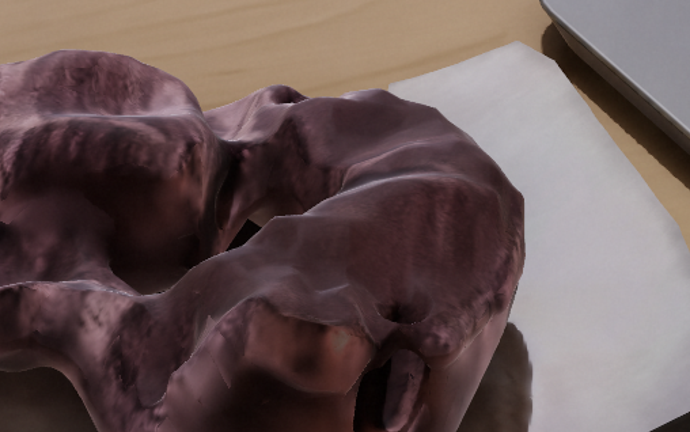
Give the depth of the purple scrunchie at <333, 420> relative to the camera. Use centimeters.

about 27.7 cm

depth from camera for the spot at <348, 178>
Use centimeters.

about 32.1 cm

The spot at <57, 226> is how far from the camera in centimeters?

about 31.4 cm

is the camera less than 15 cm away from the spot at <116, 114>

no

